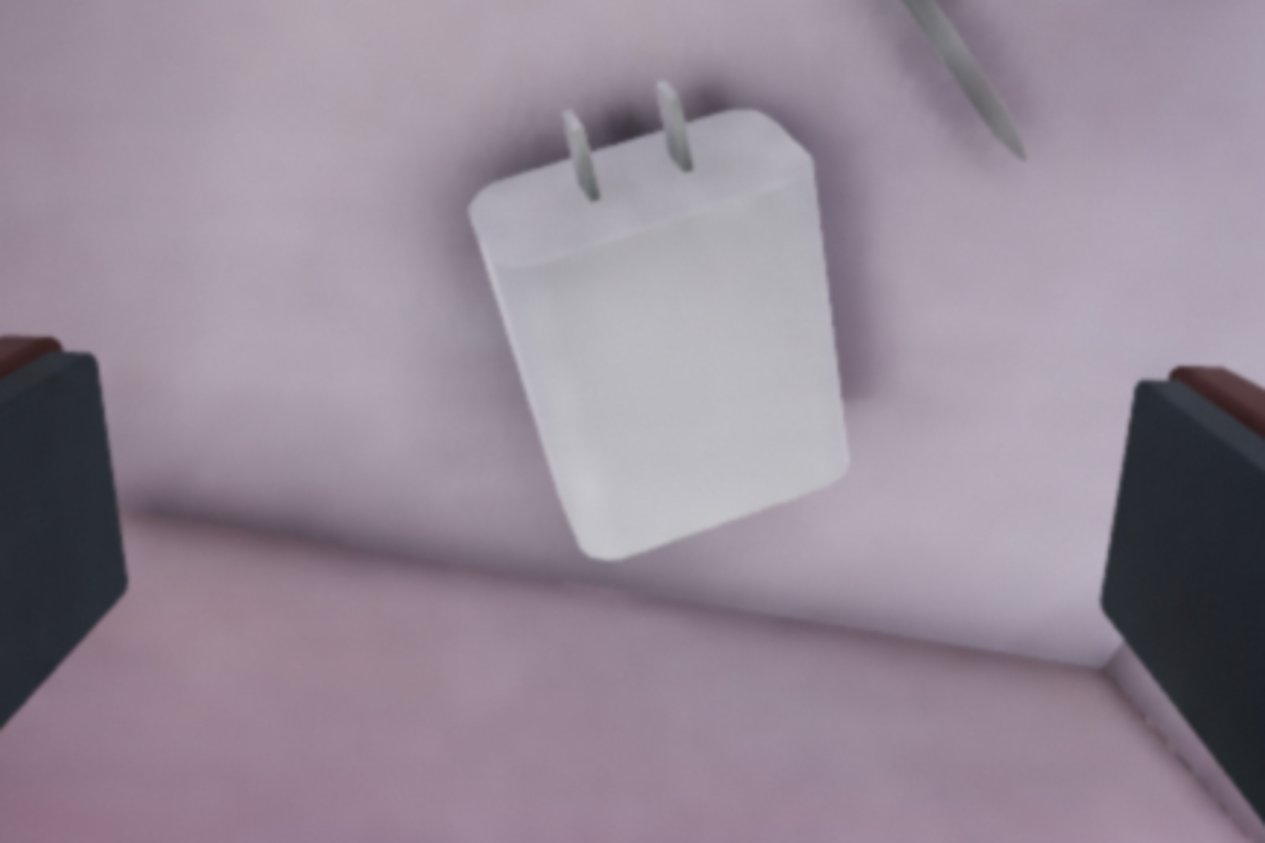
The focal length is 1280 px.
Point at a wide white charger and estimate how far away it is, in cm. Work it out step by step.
Location: (679, 402)
Edges: (626, 142), (744, 517)
Apparent size = sqrt((744 - 626)^2 + (517 - 142)^2) = 393 px
Physical size: about 5.5 cm
Distance = focal length * physical size / apparent size = 1280 * 5.5 / 393 = 17.9 cm
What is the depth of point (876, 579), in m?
0.250
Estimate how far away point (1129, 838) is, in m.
0.233
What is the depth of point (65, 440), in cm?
8.9
